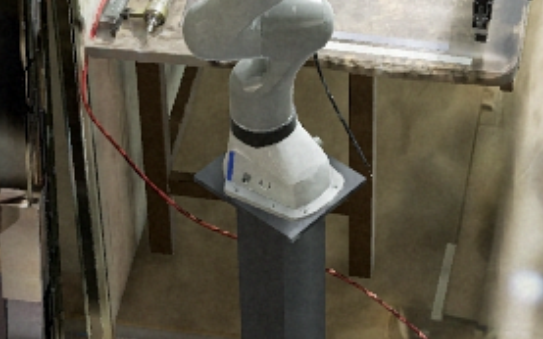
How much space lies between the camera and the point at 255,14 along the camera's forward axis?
3911 millimetres

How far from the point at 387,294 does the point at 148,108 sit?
2.205 feet

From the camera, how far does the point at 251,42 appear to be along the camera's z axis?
397.8 cm

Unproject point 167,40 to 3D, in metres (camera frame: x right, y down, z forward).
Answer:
(-0.197, -0.246, 4.530)

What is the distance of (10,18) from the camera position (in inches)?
171.47

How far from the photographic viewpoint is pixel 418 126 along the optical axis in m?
5.509

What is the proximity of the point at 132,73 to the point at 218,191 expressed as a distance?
0.820 metres

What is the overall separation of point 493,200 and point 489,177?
2.98 inches

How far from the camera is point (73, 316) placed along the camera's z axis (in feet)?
16.789

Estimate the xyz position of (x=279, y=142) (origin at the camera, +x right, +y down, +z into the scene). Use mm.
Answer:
(14, -48, 4144)

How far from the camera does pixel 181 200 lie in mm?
5348

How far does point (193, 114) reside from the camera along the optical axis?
5.553m

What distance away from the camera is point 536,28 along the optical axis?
18.852ft

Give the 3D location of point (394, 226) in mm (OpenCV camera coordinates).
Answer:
(274, 126, 5279)

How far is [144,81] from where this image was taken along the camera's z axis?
4.875 meters

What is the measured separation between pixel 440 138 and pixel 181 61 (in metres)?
1.124

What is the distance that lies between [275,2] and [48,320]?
1.221m

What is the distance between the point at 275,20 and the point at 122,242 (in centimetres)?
122.1
